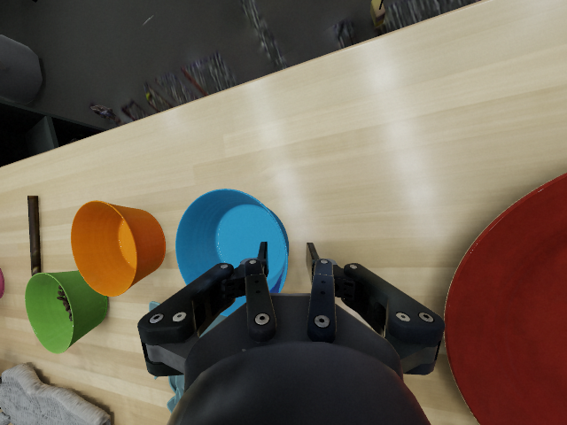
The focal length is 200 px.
Quick check: width of the orange bowl seen at <113, 233>?
That'd be about 11 cm.
I need to know which of the orange bowl seen at <113, 233> and the black hex key seen at <31, 200> is farther from the camera.
The black hex key is more distant.
Depth estimate for the green bowl seen at <39, 305>, please.
It's about 31 cm away.
